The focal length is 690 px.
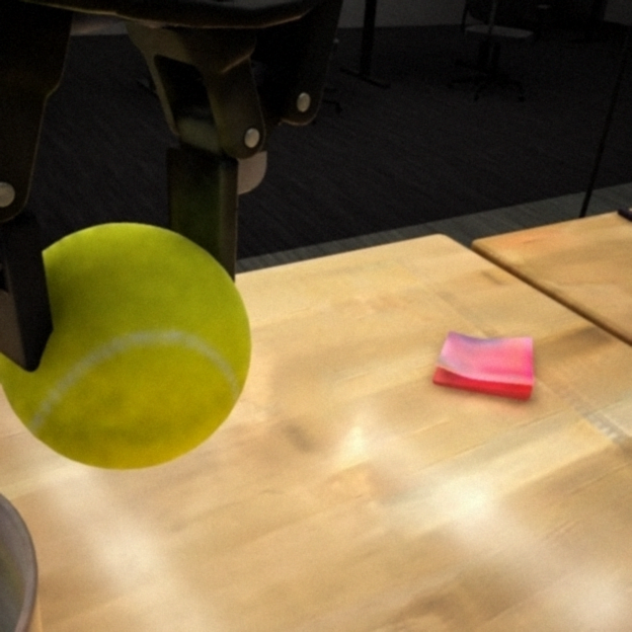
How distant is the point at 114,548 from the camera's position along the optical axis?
1.060ft

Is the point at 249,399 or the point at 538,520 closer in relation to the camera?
the point at 538,520

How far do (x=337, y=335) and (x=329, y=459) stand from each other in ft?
0.430

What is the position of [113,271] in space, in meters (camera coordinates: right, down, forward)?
(-0.046, -0.010, 0.154)

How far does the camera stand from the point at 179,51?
15.6cm

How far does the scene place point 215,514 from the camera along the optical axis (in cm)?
34.5

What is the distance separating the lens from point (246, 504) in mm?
353

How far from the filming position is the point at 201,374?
6.25 inches

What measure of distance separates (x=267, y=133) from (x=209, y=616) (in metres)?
0.215

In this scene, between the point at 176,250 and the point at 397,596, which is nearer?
the point at 176,250

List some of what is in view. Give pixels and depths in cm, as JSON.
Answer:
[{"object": "yellow ball", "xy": [173, 313], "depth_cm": 15.5}, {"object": "pink sticky notes", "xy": [467, 355], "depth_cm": 47.7}]

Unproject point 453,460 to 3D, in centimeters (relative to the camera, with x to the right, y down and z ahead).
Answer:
(7.9, 8.3, 39.4)

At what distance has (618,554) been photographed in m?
0.344

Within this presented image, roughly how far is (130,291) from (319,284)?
0.412 meters

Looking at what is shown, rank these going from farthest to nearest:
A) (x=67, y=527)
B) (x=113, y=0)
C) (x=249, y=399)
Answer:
(x=249, y=399) → (x=67, y=527) → (x=113, y=0)

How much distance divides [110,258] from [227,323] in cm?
3.1

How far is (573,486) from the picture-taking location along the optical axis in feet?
1.258

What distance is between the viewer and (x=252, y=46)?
6.04 inches
